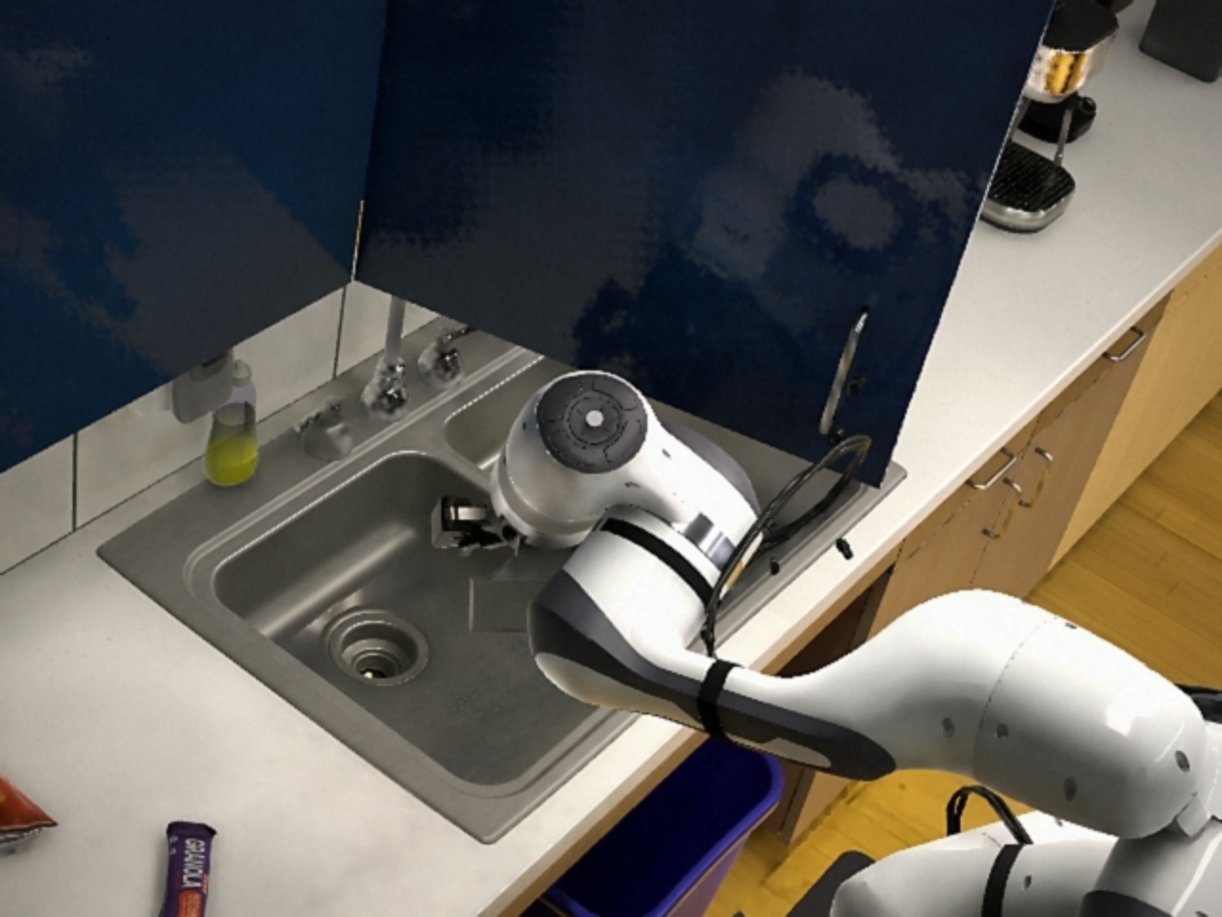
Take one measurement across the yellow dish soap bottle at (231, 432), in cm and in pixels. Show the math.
True span ≈ 5.2 cm
Edges: (210, 432), (257, 432)
Span in the image = 257 - 210 = 47 px
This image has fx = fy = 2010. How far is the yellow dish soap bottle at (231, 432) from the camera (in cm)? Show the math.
Distance from the camera = focal length * true span / span in the image = 2010 * 5.2 / 47 = 222.4 cm
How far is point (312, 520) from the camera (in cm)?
227.0
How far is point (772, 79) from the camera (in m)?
1.38
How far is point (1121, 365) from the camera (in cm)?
318.1
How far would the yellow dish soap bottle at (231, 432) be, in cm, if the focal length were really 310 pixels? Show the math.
Distance from the camera = focal length * true span / span in the image = 310 * 5.2 / 47 = 34.3 cm
